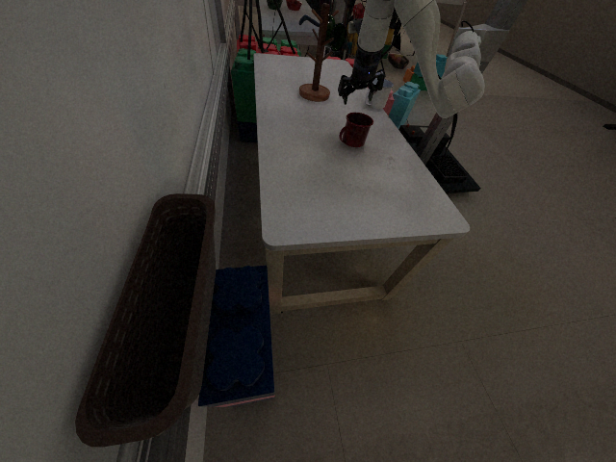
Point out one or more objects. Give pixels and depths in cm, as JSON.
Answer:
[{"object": "basket", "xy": [138, 340], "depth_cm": 34.5}, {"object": "brown wooden mug stand", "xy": [313, 90], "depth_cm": 107.8}, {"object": "red mug", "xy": [359, 127], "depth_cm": 79.8}]

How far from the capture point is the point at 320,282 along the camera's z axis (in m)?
1.090

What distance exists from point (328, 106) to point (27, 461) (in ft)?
3.944

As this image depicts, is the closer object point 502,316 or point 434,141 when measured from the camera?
point 502,316

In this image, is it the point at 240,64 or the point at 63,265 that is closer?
the point at 63,265

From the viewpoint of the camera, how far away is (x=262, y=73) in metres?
1.197

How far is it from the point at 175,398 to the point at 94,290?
0.580ft

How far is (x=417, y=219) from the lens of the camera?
26.27 inches

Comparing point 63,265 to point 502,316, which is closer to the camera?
point 63,265

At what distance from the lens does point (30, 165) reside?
0.741ft

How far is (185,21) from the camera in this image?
0.776m

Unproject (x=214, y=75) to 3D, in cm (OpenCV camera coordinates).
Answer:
(-49.3, -81.7, 120.5)

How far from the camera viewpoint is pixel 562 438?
82.6 cm

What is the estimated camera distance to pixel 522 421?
2.769 feet

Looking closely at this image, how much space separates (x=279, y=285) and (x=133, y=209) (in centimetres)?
46.3

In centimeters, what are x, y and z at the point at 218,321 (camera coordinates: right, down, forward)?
(-21.0, 21.5, 54.1)

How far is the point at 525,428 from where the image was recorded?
83.1 centimetres

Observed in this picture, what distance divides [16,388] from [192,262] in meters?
0.358
